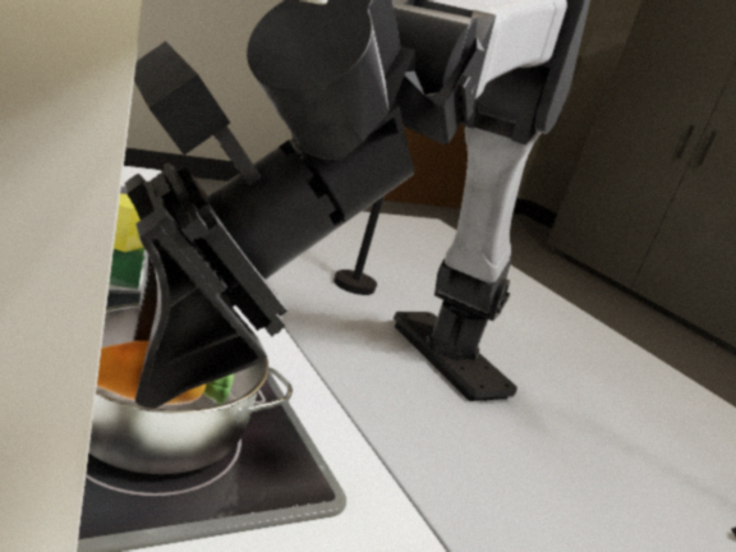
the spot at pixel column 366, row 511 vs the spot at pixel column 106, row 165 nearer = spot at pixel column 106, row 165
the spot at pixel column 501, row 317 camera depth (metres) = 1.046
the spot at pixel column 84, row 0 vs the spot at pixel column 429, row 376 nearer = spot at pixel column 84, row 0
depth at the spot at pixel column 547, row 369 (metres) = 0.904
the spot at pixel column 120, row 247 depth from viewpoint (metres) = 0.519
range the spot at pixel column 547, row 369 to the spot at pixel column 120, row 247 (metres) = 0.624
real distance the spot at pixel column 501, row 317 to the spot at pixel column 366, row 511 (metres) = 0.717
